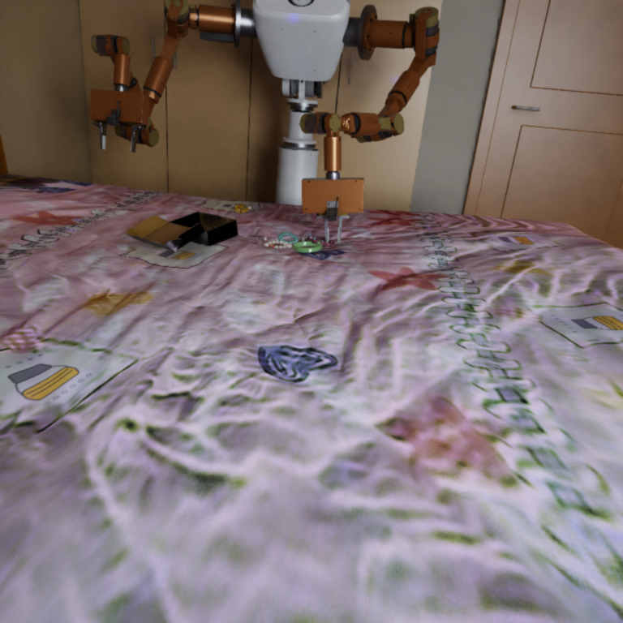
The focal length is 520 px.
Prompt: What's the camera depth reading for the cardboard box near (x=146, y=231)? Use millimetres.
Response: 1325 mm

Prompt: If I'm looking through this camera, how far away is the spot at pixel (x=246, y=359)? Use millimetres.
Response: 745 mm

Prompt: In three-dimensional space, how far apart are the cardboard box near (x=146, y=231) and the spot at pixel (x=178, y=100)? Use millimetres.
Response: 1380 mm

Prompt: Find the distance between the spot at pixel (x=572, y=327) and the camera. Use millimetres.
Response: 915 mm

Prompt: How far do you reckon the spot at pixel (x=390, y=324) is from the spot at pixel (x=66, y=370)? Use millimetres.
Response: 506 mm

